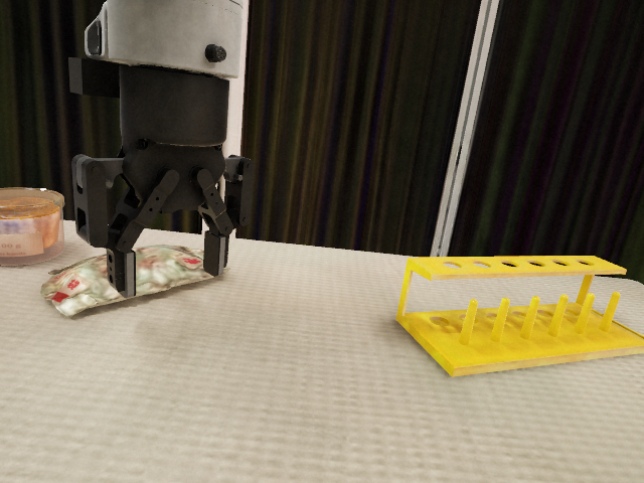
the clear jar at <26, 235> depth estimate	41.5 cm
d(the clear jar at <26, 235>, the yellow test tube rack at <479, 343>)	43.3 cm
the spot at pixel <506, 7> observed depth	84.5 cm
